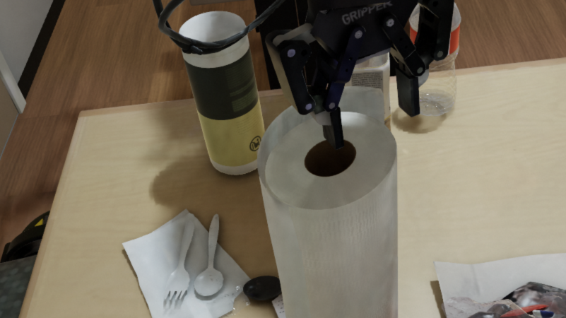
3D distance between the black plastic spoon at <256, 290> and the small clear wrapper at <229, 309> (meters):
0.042
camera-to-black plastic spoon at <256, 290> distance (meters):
0.812
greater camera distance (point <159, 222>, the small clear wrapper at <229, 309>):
point <159, 222>
